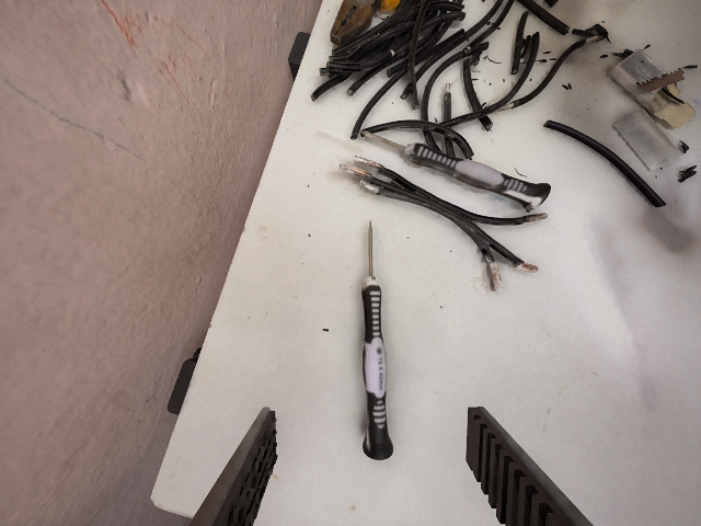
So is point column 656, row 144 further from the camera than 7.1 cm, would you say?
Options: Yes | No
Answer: Yes
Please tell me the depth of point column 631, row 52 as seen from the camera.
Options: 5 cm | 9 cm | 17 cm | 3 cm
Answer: 17 cm
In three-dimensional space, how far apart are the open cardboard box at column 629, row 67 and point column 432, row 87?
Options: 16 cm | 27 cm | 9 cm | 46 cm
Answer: 16 cm
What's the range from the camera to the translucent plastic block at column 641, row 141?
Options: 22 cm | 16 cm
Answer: 16 cm
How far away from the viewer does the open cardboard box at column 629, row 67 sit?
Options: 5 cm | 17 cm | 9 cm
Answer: 17 cm
